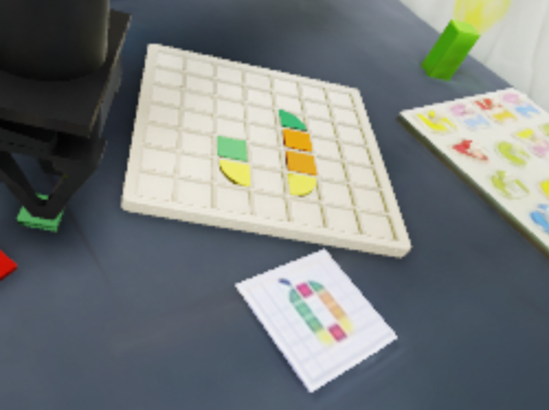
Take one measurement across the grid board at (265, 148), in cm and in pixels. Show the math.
Physical span ≈ 21.9 cm
Endpoints: (134, 126), (386, 169)
Apparent span = √((386 - 134)² + (169 - 126)²) = 256 px
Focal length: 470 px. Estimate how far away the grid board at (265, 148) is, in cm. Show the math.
Distance from the camera = focal length · physical span / apparent span = 470 · 21.9 / 256 = 40.2 cm
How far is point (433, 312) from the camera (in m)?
0.33
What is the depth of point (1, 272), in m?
0.27
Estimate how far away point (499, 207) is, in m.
0.42
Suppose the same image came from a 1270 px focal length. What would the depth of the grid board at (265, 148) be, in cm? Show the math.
Distance from the camera = focal length · physical span / apparent span = 1270 · 21.9 / 256 = 108.6 cm
